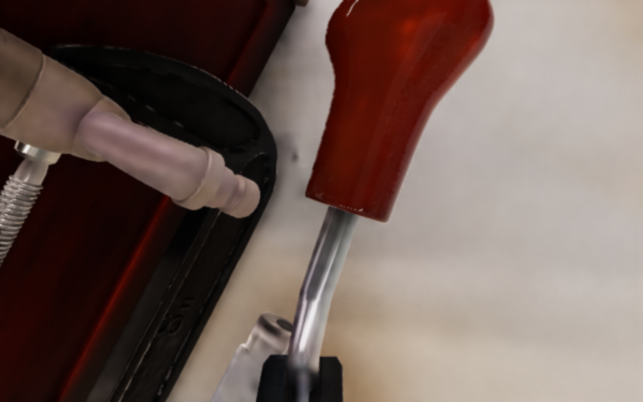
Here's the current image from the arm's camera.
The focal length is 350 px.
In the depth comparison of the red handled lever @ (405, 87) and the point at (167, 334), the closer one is the red handled lever @ (405, 87).
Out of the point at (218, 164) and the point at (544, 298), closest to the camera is the point at (218, 164).
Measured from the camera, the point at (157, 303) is 202 mm away.
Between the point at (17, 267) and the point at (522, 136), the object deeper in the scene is the point at (522, 136).
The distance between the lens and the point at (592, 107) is 201 mm.
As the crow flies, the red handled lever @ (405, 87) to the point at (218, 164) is 63 mm.
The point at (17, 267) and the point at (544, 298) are 274 mm apart.
